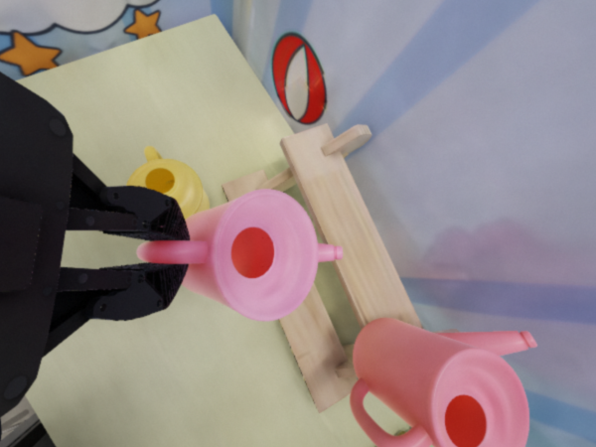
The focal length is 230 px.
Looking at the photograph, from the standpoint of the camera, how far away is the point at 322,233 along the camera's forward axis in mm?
327

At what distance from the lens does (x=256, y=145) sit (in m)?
0.454

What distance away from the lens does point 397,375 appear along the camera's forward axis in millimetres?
239

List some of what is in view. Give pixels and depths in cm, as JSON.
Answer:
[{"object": "light pink watering can", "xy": [247, 267], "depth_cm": 28.2}, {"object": "coral pink watering can", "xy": [440, 405], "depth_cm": 20.5}]

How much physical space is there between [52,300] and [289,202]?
0.496ft

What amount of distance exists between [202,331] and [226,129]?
376mm

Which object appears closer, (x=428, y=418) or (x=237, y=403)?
(x=428, y=418)

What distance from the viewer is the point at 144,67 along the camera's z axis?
408 mm

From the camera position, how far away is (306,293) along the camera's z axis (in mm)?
192

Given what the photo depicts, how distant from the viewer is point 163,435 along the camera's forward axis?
34.6 cm

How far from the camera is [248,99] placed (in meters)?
0.462

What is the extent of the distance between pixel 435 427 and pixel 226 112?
1.707 feet

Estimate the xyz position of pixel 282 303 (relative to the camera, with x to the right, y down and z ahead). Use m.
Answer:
(-0.015, 0.061, 0.178)

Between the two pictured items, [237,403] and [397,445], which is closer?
[397,445]

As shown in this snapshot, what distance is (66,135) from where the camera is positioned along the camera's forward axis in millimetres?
59

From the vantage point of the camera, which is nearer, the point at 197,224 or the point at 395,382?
the point at 197,224

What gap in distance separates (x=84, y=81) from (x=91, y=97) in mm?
33

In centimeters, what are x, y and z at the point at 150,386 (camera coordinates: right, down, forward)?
(-24.1, 26.2, 34.8)
